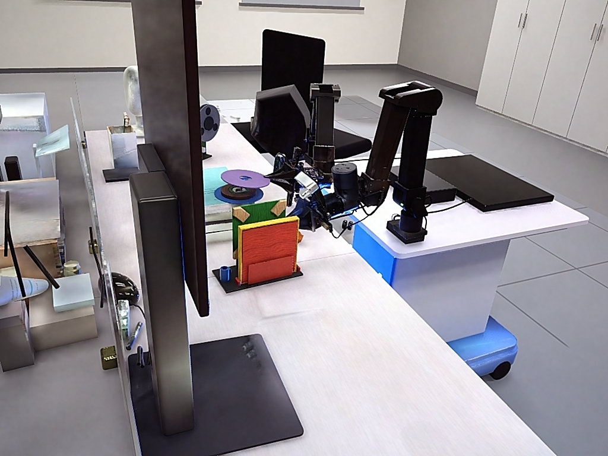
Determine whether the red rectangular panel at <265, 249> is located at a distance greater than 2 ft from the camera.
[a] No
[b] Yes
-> b
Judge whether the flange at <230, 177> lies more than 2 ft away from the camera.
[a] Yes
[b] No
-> a
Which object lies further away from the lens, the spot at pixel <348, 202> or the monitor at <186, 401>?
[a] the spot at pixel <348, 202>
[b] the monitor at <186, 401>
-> a
